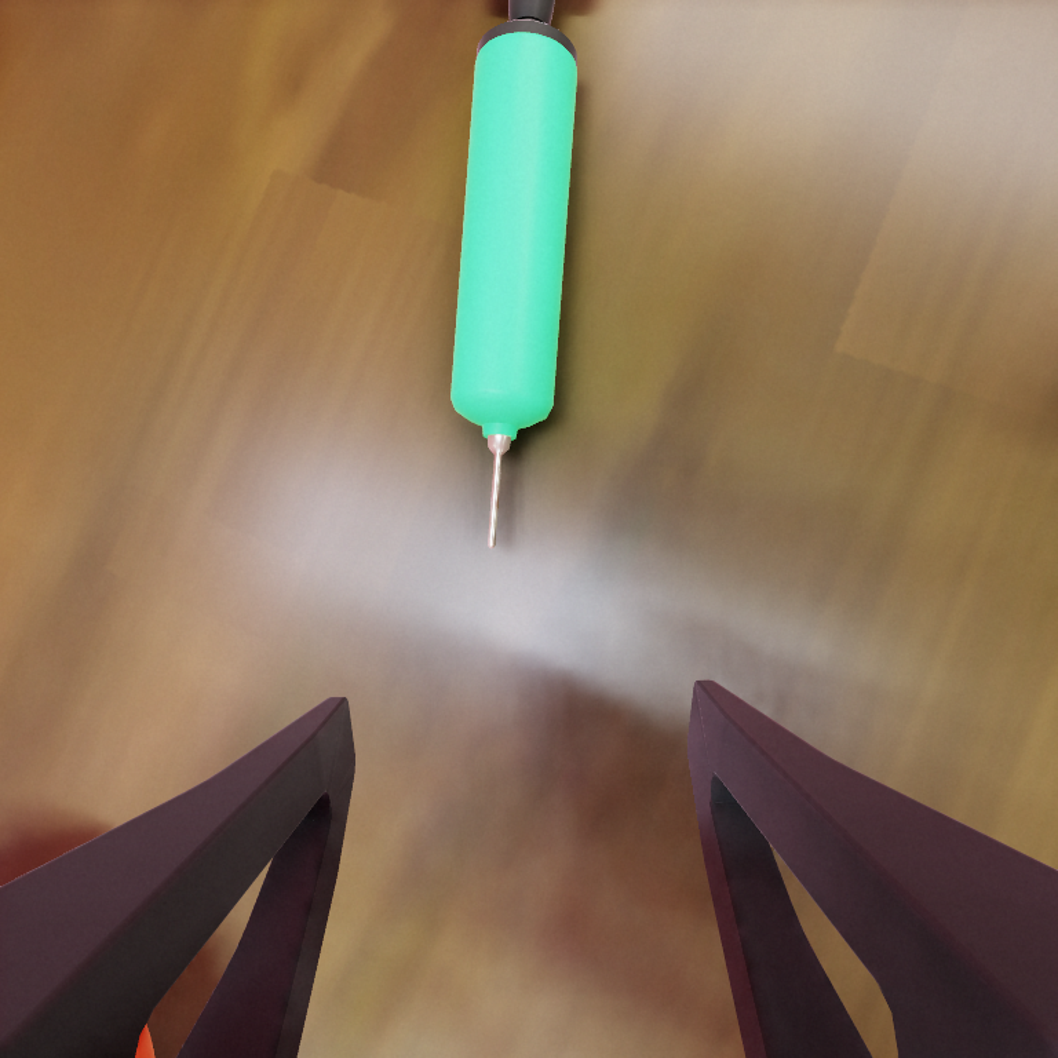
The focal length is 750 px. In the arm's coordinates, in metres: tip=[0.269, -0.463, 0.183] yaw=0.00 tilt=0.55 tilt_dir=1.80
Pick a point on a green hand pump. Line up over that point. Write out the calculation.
Green hand pump: at (511, 234)
Spot straight below the gripper: (572, 667)
Error right in the image ≈ -0.012 m
Error up in the image ≈ 0.115 m
Image right, in the arm's axes = (cos(yaw), sin(yaw)) = (cos(0.00), sin(0.00)) = (1.000, 0.000)
Image up, in the arm's axes = (-sin(yaw), cos(yaw)) = (0.000, 1.000)
Move = error right × image right + error up × image up = -0.012 × (1.000, 0.000) + 0.115 × (0.000, 1.000) = (-0.012, 0.115) m
Goal = tip + move = (0.269, -0.463) + (-0.012, 0.115) = (0.257, -0.348) m
Distance to move = √((-0.012)² + 0.115²) = 0.116 m
Lined up already (within 0.02 m)? 0.116 ≥ 0.02, so no
